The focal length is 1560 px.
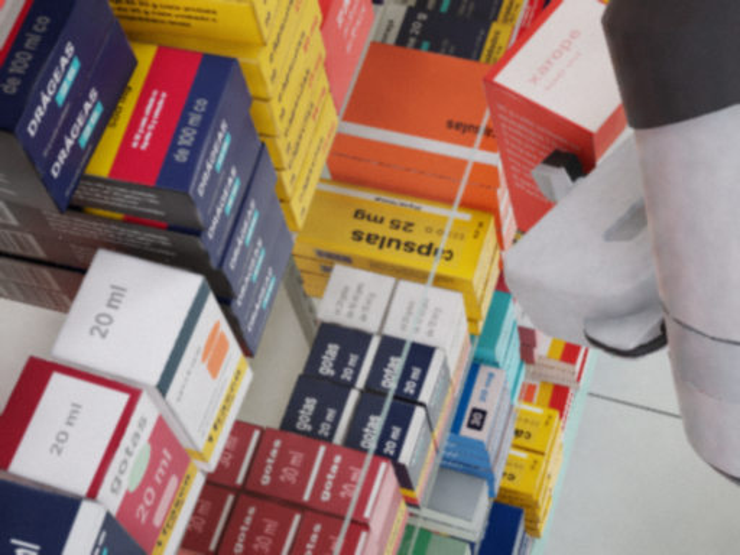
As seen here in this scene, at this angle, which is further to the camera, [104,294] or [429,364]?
[429,364]

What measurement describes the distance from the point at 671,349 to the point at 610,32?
0.316ft

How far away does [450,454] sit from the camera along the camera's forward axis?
4.120 feet

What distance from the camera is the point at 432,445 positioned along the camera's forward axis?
989mm

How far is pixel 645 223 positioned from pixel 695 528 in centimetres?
120.4

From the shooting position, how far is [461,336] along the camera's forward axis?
1002mm

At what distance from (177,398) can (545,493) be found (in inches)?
42.58

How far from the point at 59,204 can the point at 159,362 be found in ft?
0.200

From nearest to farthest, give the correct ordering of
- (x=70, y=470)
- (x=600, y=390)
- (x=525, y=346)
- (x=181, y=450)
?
(x=70, y=470) < (x=181, y=450) < (x=525, y=346) < (x=600, y=390)

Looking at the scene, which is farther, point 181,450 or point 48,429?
point 181,450

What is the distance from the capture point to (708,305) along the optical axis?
41.6cm

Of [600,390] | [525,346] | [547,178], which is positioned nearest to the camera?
[547,178]

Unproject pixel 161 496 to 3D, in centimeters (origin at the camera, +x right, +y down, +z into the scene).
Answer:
(-7.0, 7.3, 52.1)

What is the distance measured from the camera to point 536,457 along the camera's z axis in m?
1.490

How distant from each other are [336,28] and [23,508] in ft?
0.742

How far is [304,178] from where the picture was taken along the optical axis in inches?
23.23

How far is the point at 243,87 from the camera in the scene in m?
0.496

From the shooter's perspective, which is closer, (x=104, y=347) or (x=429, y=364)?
(x=104, y=347)

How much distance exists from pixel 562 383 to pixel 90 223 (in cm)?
120.2

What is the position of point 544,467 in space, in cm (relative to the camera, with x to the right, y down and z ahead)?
(16.8, 18.4, 150.5)

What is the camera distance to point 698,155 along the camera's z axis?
0.397m

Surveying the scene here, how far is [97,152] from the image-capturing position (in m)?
0.477

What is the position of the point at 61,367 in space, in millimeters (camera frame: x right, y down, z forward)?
(-97, 28, 490)
